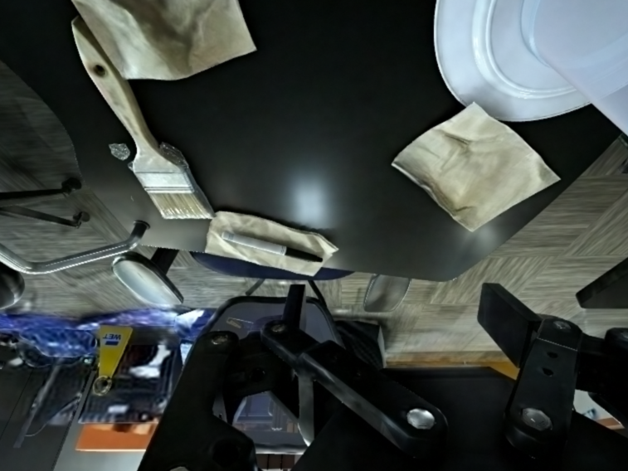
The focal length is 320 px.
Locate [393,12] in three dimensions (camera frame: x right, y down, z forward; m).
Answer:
(0.054, -0.149, 0.225)

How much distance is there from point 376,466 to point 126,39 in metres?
0.275

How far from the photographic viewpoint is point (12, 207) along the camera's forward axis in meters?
1.341

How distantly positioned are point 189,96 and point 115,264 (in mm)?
536

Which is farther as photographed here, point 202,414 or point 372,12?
point 372,12

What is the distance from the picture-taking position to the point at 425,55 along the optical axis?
246 mm

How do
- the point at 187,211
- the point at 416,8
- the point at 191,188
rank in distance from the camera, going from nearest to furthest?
the point at 416,8 < the point at 191,188 < the point at 187,211

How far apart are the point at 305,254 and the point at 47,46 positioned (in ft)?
1.024

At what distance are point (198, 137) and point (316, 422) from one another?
11.16 inches

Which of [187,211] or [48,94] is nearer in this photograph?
[48,94]

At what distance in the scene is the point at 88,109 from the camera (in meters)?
0.291

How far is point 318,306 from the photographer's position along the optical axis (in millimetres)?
1056

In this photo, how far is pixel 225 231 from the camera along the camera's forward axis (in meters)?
0.422

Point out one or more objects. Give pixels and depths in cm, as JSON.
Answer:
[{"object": "beige napkin", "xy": [493, 172], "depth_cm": 33.0}, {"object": "paint brush", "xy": [163, 177], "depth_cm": 33.3}]

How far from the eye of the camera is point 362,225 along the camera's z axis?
409 millimetres

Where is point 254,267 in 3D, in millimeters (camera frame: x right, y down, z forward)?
(-176, 100, 963)

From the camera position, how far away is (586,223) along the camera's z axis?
150.4cm

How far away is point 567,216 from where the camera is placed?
146.9 centimetres
